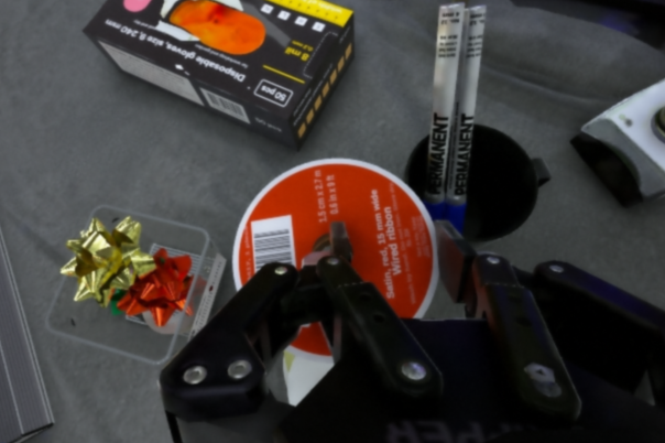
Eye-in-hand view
TCP lateral offset to the black glove box at (287, 55) (cm): 6.5 left
lateral and vertical TCP move to the gold bow at (100, 257) (cm): 18.5 left; 4.1 down
the gold bow at (100, 257) forward distance from tips along the gripper's axis (cm): 5.2
wrist-cam vertical offset from the tool axis to the black glove box at (287, 55) (cm): 9.0 up
